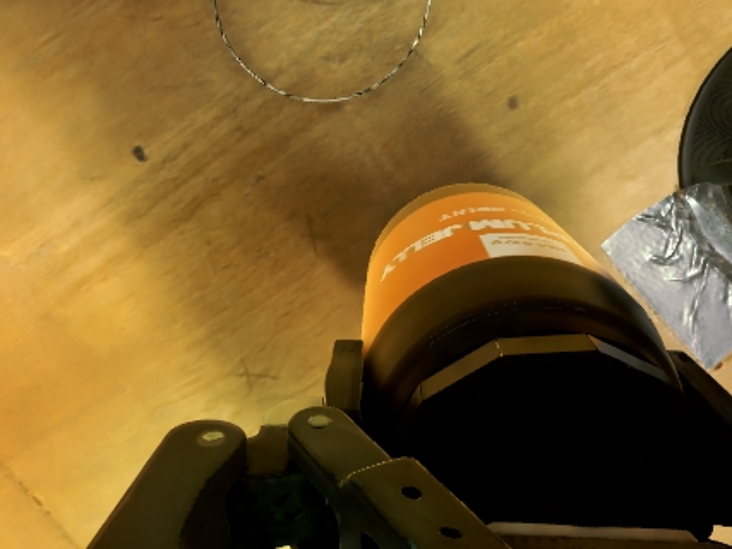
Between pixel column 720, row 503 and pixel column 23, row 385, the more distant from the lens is pixel column 23, row 385.
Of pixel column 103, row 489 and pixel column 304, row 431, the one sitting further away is pixel column 103, row 489.
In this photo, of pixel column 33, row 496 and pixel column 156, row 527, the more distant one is pixel column 33, row 496.
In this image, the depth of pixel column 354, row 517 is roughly 3.7 in.
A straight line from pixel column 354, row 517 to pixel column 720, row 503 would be 3.1 in long.
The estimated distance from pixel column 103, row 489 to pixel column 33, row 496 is 1.3 in.
